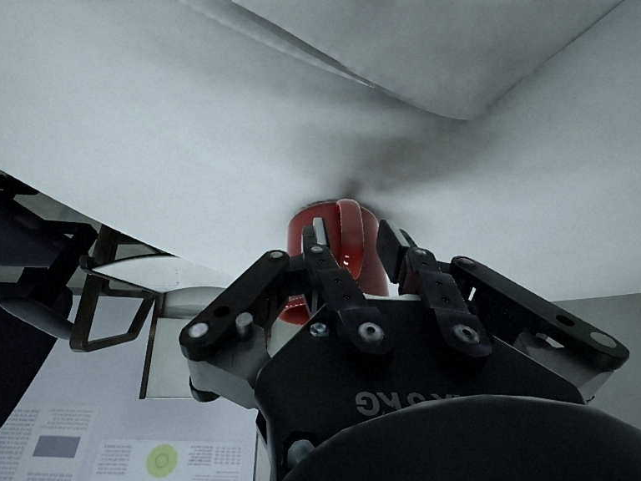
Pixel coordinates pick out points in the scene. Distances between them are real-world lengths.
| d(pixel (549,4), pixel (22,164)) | 28.4 cm |
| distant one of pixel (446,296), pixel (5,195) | Pixel (5,195) |
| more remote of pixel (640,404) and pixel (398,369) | Pixel (640,404) |
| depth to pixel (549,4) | 9.0 cm |
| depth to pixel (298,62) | 12.2 cm |
